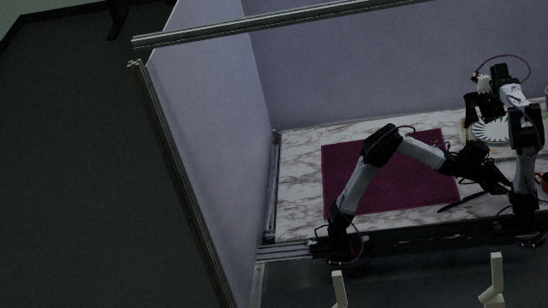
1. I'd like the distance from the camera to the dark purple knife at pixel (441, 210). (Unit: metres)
2.71
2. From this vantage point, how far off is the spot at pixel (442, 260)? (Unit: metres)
2.51
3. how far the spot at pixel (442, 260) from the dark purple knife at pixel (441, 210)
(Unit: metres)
0.25
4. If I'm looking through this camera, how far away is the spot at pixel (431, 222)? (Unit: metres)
2.68
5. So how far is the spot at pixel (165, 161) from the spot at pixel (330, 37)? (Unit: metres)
1.29
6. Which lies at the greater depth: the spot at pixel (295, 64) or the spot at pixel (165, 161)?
spot at pixel (295, 64)
